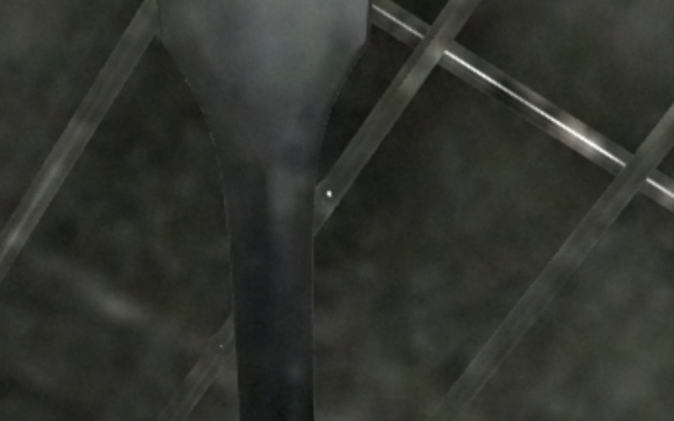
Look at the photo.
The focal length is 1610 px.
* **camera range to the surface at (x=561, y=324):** 0.217 meters
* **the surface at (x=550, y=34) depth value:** 0.199 meters
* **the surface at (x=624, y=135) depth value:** 0.204 meters
